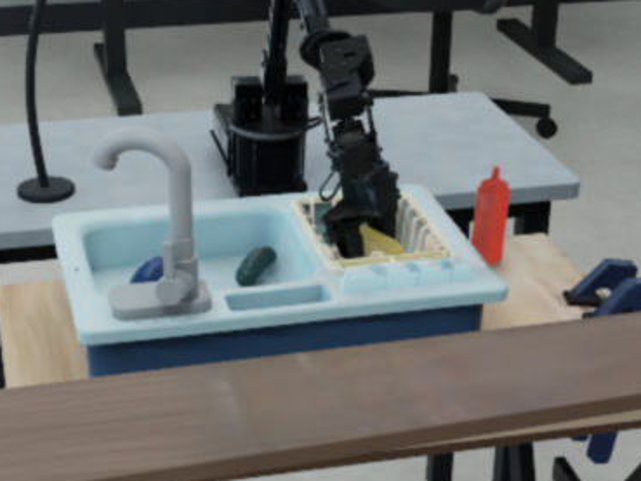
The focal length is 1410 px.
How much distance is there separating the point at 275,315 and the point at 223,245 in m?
0.24

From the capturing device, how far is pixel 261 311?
1.23 metres

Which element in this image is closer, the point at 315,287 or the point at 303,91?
the point at 315,287

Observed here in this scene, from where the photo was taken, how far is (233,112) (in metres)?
1.71

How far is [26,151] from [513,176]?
0.64 metres

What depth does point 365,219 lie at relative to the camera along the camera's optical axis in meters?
1.41

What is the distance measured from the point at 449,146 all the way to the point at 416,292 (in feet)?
2.22

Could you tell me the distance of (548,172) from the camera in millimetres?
1836

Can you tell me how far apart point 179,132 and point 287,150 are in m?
0.29

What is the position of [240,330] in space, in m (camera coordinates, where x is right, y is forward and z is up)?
(-0.071, 1.239, -0.080)

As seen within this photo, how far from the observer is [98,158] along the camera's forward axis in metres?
1.19

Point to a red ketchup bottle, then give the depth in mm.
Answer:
[494, 228], 1509 mm

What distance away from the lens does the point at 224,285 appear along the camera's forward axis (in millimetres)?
1404

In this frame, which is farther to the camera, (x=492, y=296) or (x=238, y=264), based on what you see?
(x=238, y=264)

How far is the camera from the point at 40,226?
165.5 centimetres

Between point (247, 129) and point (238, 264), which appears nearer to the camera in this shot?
point (238, 264)

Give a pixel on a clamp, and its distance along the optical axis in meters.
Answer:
[593,282], 1.433 meters

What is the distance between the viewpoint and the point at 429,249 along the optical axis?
137.0cm

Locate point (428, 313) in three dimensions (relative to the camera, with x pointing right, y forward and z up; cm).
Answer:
(9.8, 128.0, -6.6)
